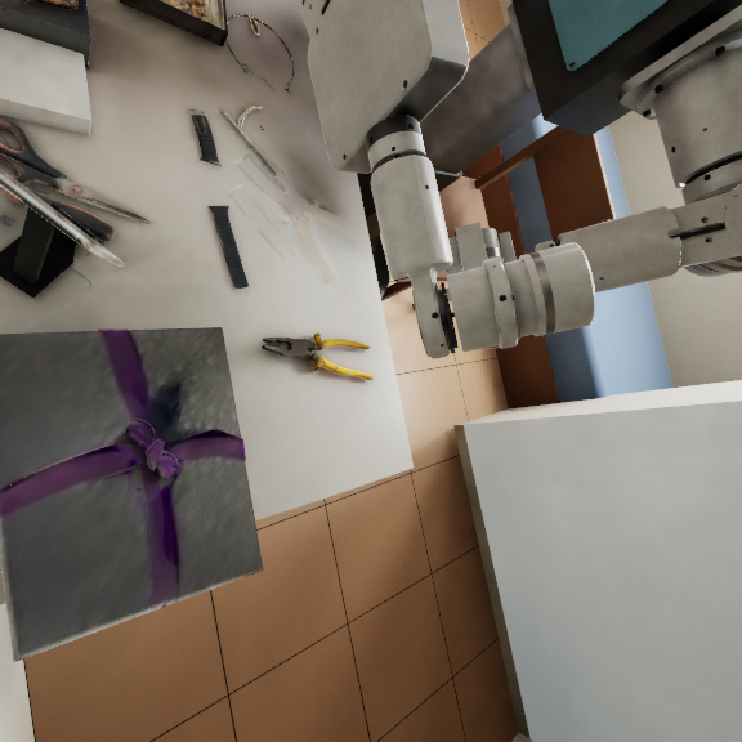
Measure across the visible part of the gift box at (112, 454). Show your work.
Actual size ≈ 30.0 cm
Edge pixels: (94, 331), (137, 615)
Size in pixels = √((137 - 94)² + (615 - 331)²) = 287 px
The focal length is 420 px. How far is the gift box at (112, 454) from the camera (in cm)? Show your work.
Depth = focal length × actual size / size in pixels = 420 × 30.0 / 287 = 43.9 cm
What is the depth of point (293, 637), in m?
1.352
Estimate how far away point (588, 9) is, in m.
0.611
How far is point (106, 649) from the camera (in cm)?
106.7
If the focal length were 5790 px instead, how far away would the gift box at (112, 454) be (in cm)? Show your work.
Depth = focal length × actual size / size in pixels = 5790 × 30.0 / 287 = 605.2 cm
